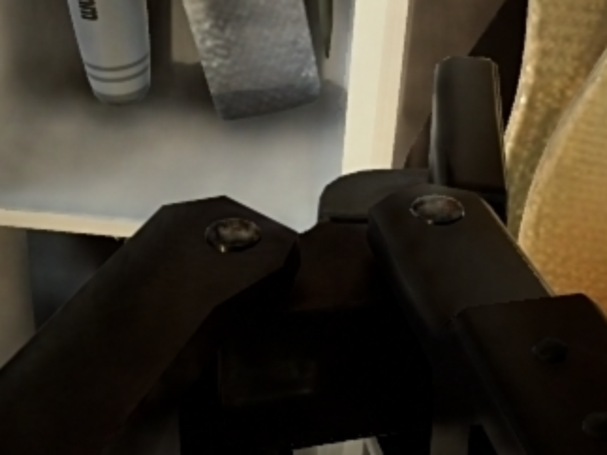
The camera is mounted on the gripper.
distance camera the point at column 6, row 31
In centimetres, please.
31.8 centimetres
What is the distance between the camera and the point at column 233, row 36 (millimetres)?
311 millimetres
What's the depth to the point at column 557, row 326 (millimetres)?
100 millimetres
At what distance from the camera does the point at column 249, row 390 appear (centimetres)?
11.9 centimetres
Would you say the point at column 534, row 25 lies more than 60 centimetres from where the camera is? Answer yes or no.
No
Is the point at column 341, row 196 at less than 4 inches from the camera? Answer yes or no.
No
